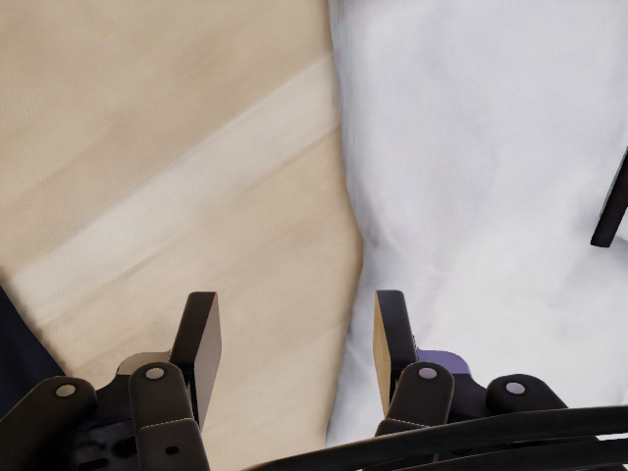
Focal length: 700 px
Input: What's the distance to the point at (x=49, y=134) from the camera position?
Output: 11.1 inches
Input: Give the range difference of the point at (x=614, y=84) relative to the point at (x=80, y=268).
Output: -1.7 inches
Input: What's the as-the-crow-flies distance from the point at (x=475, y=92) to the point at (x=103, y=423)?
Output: 7.2 inches
